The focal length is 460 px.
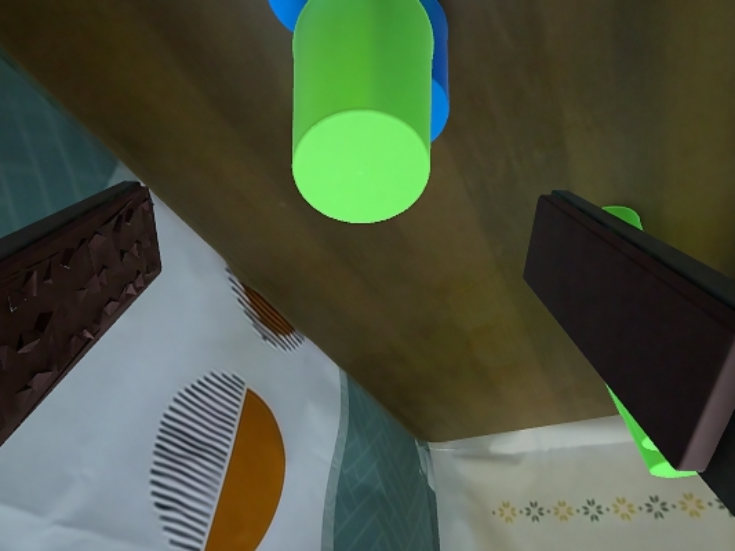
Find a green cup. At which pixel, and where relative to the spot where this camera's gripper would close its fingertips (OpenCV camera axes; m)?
(374, 178), offset (0.007, -0.021, 0.045)

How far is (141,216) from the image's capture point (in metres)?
0.088

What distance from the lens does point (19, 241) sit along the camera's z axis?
0.060m

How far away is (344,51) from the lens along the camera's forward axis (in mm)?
143

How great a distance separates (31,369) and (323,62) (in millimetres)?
121

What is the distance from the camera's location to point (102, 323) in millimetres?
75

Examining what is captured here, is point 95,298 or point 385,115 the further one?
point 385,115

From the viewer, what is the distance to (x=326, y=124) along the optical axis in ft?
0.420

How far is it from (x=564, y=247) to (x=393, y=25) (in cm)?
11.1

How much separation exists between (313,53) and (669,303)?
13.5 centimetres

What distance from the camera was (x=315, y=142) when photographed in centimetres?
13.3

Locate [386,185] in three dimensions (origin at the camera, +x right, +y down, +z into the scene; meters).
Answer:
(0.006, -0.029, 0.145)

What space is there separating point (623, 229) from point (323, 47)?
116 millimetres

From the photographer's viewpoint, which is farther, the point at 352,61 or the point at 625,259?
the point at 352,61

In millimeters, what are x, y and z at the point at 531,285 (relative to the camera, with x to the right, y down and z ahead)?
(35, 2, 98)

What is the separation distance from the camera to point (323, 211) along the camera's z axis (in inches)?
6.01

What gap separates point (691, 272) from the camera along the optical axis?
5.9 centimetres

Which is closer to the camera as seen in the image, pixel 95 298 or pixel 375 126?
pixel 95 298
